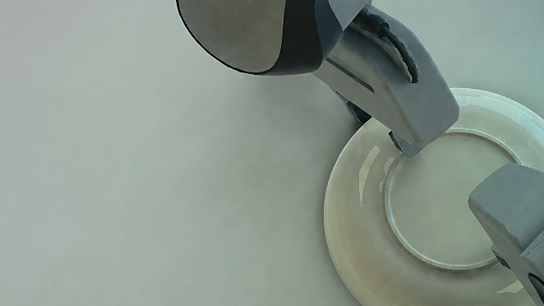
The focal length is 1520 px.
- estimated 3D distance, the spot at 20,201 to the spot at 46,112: 67mm
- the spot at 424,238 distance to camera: 999mm
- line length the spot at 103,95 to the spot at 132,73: 26mm
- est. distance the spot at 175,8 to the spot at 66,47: 83mm
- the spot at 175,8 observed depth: 1106mm
